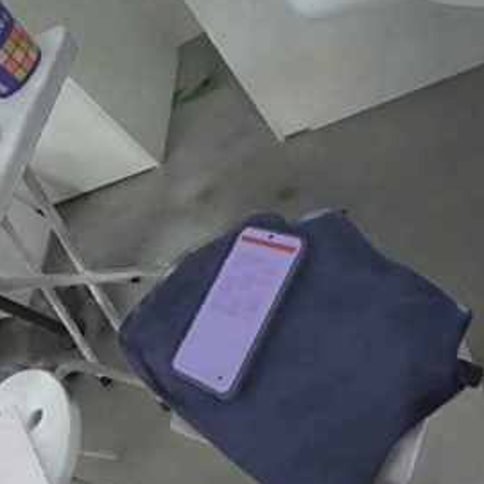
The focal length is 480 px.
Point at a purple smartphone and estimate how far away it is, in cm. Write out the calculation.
Location: (260, 269)
Endpoints: (200, 386), (277, 231)
Span in pixels = √((277 - 200)² + (386 - 231)²) = 173 px
Real span ≈ 15.9 cm
Depth = focal length × real span / span in pixels = 480 × 15.9 / 173 = 44.1 cm
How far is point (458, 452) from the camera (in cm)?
51.7
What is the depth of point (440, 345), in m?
0.36
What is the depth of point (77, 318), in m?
1.61
